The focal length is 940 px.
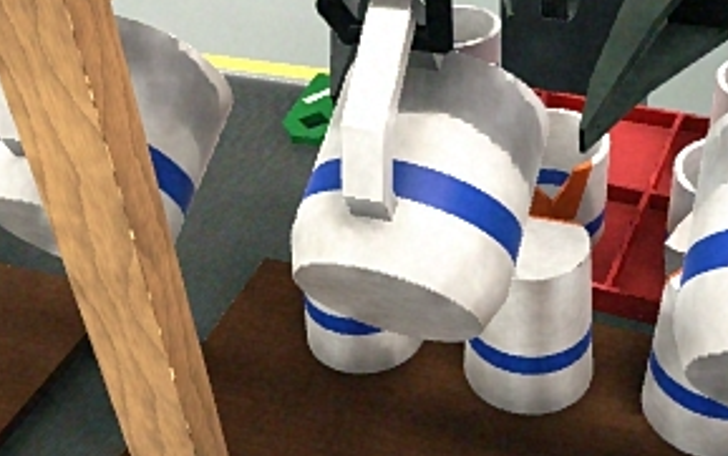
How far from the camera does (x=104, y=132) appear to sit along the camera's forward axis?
0.591 feet

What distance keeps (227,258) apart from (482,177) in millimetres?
281

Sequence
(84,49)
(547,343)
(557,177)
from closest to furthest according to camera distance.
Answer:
(84,49), (547,343), (557,177)

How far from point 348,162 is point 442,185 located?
2.4cm

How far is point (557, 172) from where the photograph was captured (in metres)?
0.464

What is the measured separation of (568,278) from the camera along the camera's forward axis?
1.107 ft

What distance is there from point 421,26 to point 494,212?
0.154 feet

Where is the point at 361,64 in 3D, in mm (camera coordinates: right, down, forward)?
(-1, -35, 201)

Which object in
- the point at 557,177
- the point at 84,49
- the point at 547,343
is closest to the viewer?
the point at 84,49

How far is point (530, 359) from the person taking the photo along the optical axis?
35.5 cm

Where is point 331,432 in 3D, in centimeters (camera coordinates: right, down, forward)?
(-1.3, 8.0, 37.4)

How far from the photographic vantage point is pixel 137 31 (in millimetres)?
258

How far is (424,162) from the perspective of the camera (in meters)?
0.216

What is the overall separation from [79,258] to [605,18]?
98.3 centimetres

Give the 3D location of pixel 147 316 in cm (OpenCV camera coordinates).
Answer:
(-4.8, 1.9, 21.0)

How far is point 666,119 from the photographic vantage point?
52.9 centimetres

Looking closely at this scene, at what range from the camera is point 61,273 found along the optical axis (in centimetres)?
48.3

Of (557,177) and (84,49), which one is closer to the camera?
(84,49)

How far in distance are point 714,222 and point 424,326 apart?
0.246 feet

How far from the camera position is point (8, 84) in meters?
0.181

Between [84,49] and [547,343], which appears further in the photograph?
[547,343]

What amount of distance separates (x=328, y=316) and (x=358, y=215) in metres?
0.176
